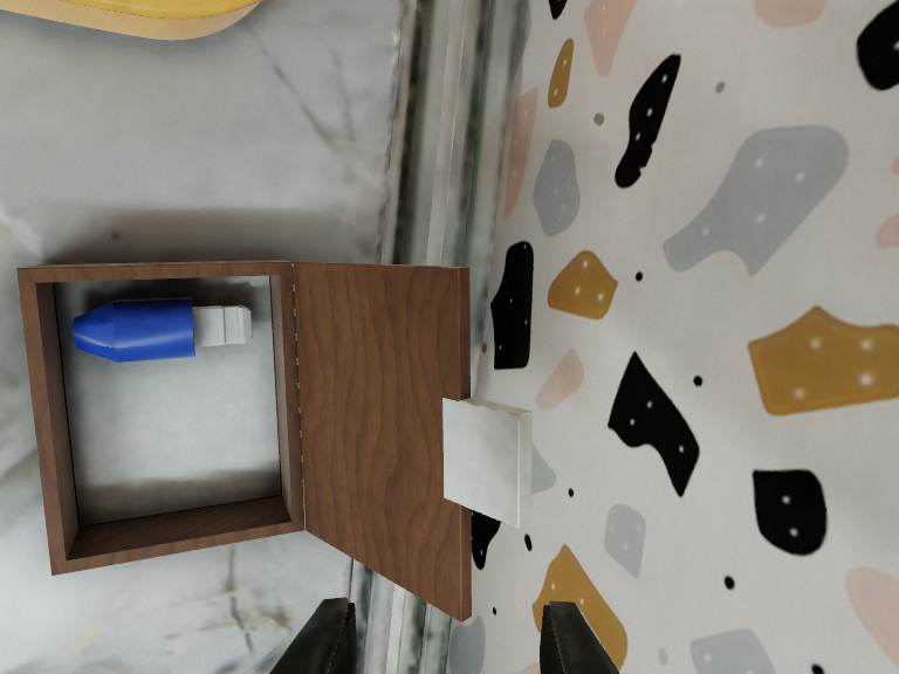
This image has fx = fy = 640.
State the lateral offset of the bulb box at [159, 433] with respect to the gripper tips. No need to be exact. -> left: 4 in
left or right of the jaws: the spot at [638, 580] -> right
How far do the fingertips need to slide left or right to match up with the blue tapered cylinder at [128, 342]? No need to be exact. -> left: 4 in
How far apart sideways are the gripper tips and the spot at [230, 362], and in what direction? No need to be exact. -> left: 3 in
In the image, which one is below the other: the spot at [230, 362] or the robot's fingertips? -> the robot's fingertips
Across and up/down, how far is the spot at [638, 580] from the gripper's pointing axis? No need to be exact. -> right: 2 in / down: 3 in
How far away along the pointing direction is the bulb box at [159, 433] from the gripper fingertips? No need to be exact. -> 4 in
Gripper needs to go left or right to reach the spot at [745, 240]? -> right
